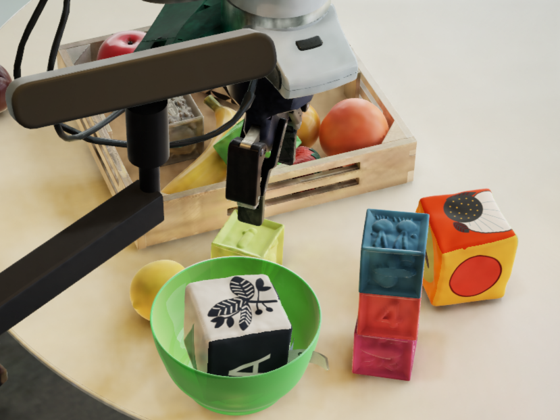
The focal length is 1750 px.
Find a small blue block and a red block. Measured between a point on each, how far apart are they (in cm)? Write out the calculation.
Small blue block: pixel (394, 235), depth ≈ 151.4 cm
Red block: pixel (399, 321), depth ≈ 155.4 cm
Gap in the image plane ≈ 7.6 cm
Depth gap = 155.4 − 151.4 = 4.0 cm
Total distance = √(gap in the image plane² + depth gap²) = √(7.6² + 4.0²) = 8.6 cm
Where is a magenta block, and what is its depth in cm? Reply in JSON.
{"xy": [389, 352], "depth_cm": 158.1}
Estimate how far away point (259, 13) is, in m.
1.360
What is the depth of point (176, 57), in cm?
111.5
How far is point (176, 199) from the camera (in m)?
1.705
